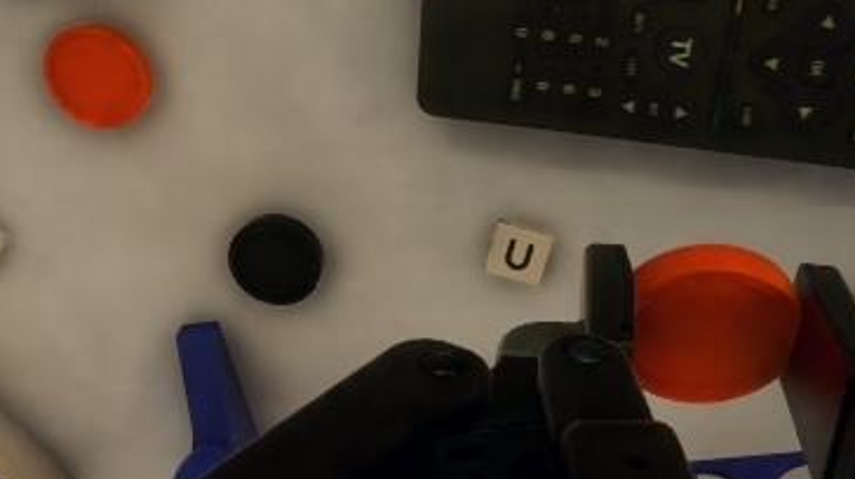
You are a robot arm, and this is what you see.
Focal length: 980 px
- Where do I need to move, side to side and up and down, to be pointing at the black remote control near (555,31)?
- 1.2in to the left / 0.9in up
- Work out how far left or right the black chip near (264,245) is from the claw.
- 5.0in to the left
- Tell me whether the jaws would still fall short of the black chip near (264,245) once pushed 7in along their axis.
- no
- How far does the camera sit from the black remote control?
- 10.6in
